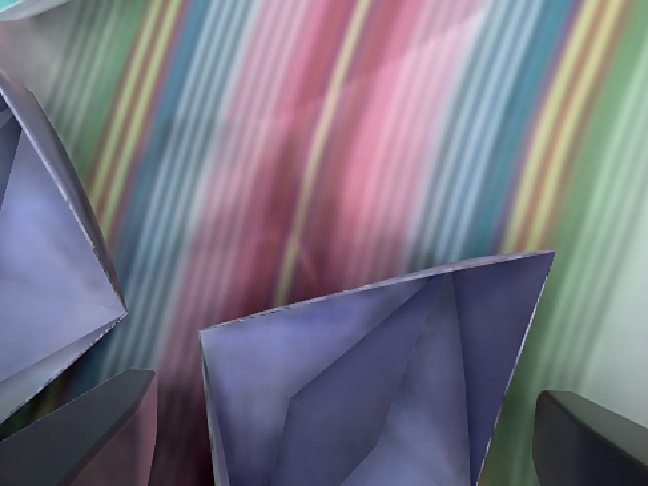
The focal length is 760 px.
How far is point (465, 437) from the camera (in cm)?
11.4
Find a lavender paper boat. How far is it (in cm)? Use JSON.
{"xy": [363, 434], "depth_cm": 9.4}
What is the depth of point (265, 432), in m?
0.108
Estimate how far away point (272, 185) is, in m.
0.117
